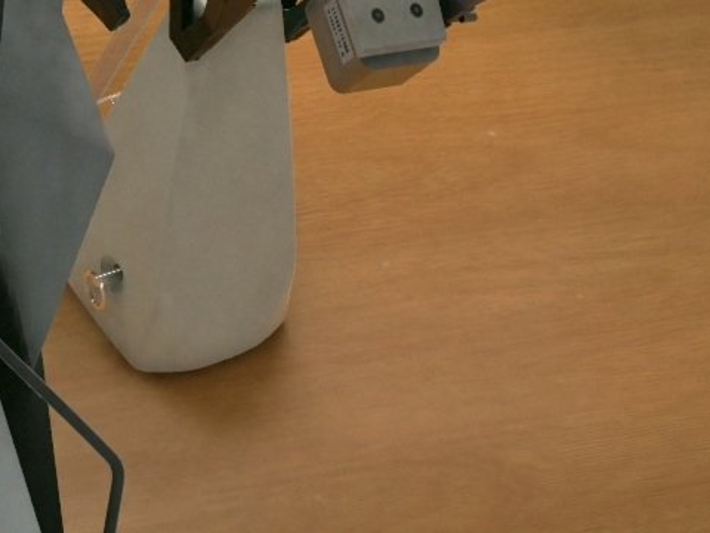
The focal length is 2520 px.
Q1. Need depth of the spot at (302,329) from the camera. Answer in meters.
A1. 1.21 m.

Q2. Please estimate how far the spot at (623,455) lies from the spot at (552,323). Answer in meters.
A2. 0.08 m.

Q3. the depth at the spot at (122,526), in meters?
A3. 1.12 m.

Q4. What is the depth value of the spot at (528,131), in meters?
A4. 1.33 m.

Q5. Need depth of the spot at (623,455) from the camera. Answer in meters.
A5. 1.20 m.

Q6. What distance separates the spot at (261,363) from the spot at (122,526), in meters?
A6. 0.12 m.

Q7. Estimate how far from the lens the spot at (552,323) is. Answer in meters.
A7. 1.25 m.

